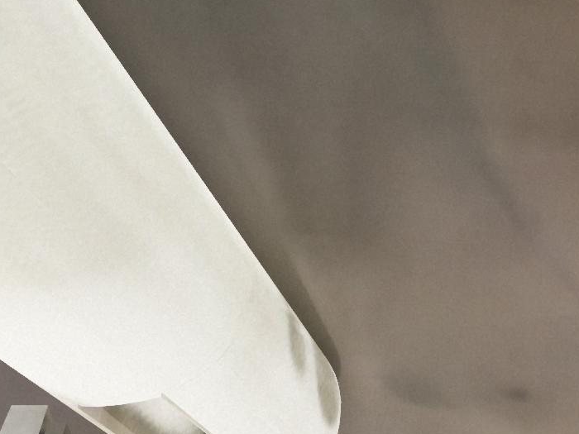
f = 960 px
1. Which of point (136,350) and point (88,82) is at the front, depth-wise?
point (88,82)
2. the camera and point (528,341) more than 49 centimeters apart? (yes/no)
no
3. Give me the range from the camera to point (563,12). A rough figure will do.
roughly 17 centimeters
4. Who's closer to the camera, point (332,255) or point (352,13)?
point (352,13)
